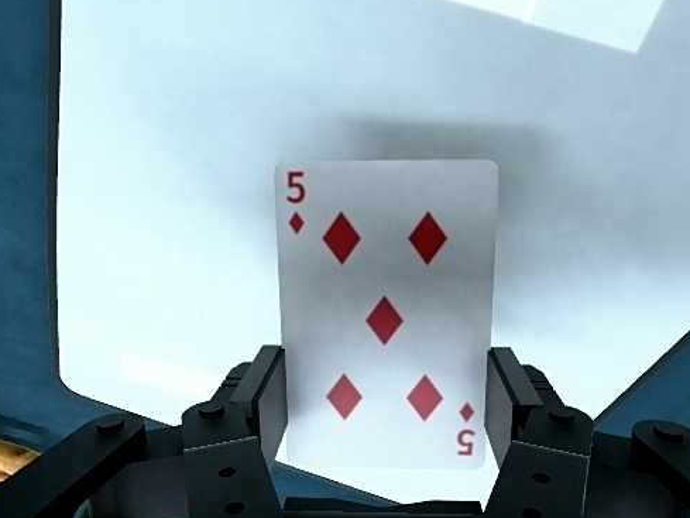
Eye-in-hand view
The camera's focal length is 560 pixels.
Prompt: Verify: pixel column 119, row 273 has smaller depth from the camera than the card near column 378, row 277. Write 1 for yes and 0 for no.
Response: 0

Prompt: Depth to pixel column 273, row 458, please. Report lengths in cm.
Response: The camera sees pixel column 273, row 458 at a depth of 13.5 cm.

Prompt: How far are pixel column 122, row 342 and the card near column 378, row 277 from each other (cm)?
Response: Pixel column 122, row 342 and the card near column 378, row 277 are 14.5 cm apart.

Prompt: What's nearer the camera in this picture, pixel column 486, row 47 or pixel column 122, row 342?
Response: The nearer to the camera, of pixel column 486, row 47 and pixel column 122, row 342, is pixel column 486, row 47.

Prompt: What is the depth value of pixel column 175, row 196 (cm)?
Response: From where the picture was taken, pixel column 175, row 196 is about 19.0 cm away.

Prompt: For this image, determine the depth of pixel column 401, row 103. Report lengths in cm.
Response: The picture puts pixel column 401, row 103 at a depth of 15.7 cm.

